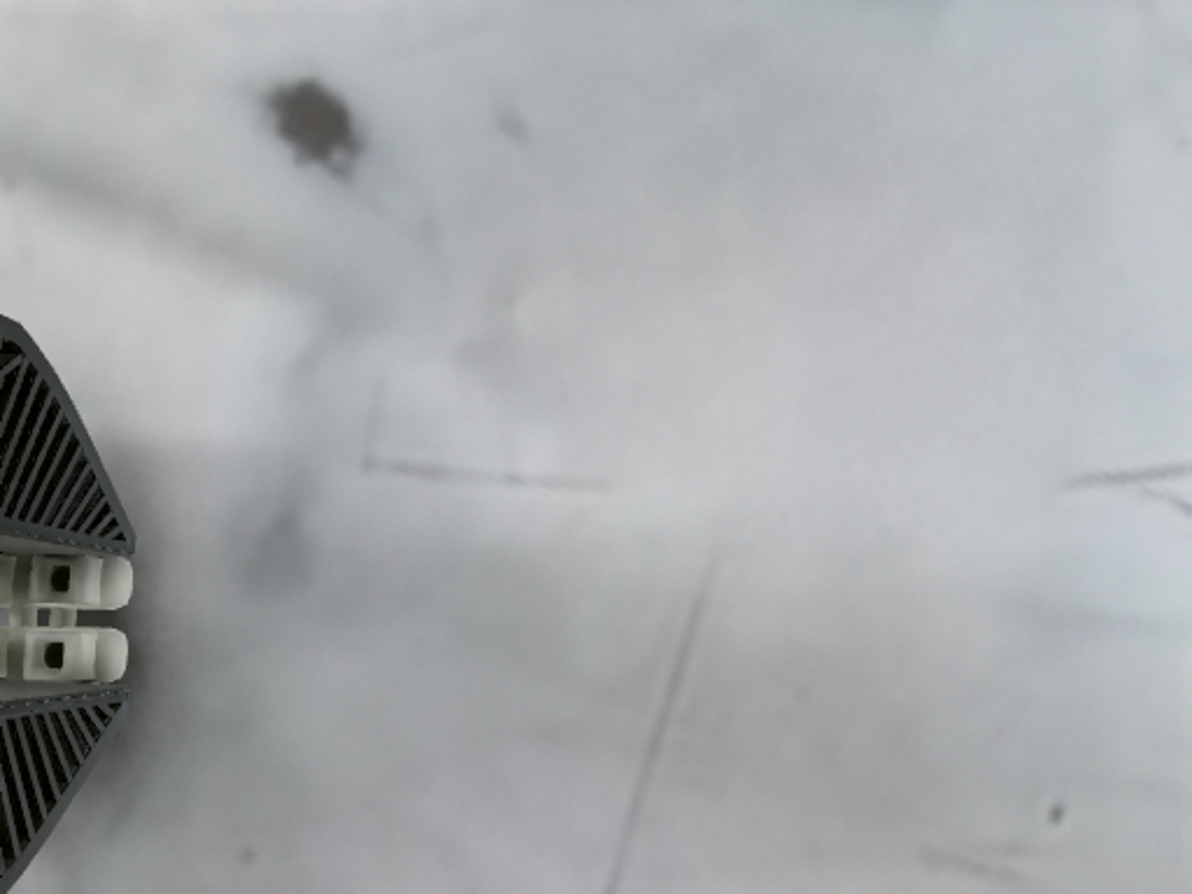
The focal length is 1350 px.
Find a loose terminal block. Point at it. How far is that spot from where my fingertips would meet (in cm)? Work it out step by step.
Where the fingertips would meet: at (41, 617), depth ≈ 19.1 cm
Loose terminal block: at (43, 576), depth ≈ 18.2 cm
Forward = object depth − fingertip depth = 18.2 − 19.1 = -0.9 cm
Right of the fingertips ≈ 0.4 cm
Down from the fingertips ≈ -0.7 cm
Distance = √(forward² + right² + down²) = √((-0.9)² + 0.4² + (-0.7)²) = 1.2 cm
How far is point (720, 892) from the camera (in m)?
0.189
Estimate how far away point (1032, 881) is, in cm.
18.7
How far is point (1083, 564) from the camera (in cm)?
19.3
